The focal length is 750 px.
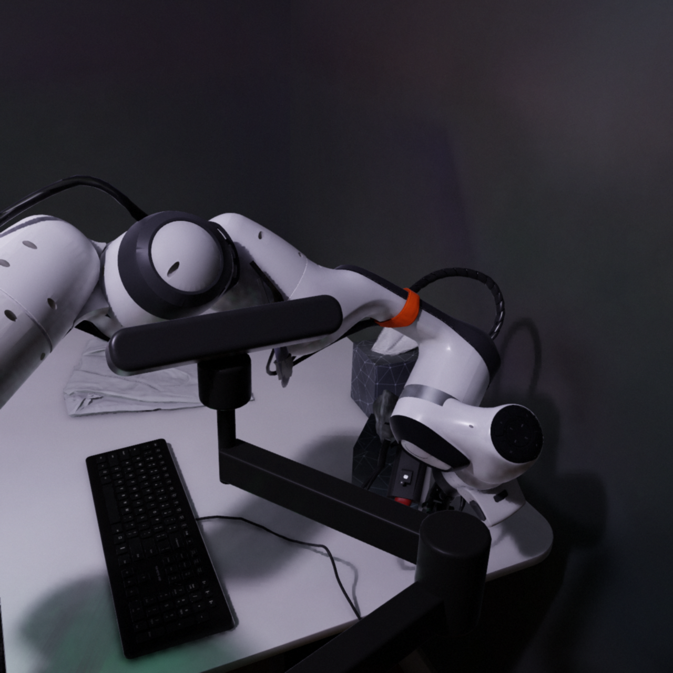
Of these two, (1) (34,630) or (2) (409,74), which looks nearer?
(1) (34,630)

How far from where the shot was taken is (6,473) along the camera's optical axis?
1.247 meters

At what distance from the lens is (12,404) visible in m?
1.448

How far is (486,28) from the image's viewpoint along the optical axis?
116.8cm

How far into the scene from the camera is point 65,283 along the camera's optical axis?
2.216 feet

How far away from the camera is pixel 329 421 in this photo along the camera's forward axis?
1431 millimetres

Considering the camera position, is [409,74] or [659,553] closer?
[659,553]

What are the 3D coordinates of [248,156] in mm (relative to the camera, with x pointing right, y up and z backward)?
(-232, 474, -1966)

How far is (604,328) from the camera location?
103.0 cm

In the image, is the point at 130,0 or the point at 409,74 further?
the point at 130,0

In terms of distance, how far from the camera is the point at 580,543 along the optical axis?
3.762 feet

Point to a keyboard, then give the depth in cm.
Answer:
(155, 522), 112.2 cm

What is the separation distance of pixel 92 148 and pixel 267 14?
54.0 cm

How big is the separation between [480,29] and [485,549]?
945 millimetres

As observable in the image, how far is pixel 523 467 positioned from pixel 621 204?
36.9cm

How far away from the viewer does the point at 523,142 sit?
1.127 meters

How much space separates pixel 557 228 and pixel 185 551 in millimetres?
710

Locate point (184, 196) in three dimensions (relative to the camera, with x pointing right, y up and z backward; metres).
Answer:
(-0.395, 0.362, -1.938)
